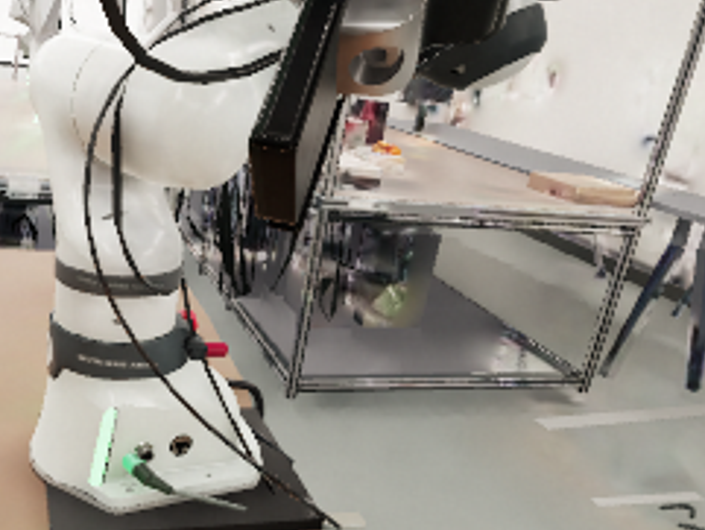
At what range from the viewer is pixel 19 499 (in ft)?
2.001

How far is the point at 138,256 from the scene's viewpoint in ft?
1.902

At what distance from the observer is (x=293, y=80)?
0.369ft

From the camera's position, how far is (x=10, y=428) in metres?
0.708

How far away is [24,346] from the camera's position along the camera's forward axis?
0.886 m

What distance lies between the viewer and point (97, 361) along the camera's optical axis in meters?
0.589

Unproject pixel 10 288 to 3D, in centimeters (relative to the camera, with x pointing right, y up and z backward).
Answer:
(-53.9, -3.7, -105.7)

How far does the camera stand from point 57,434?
616 millimetres

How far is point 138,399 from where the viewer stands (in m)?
0.612

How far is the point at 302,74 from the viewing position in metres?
0.113
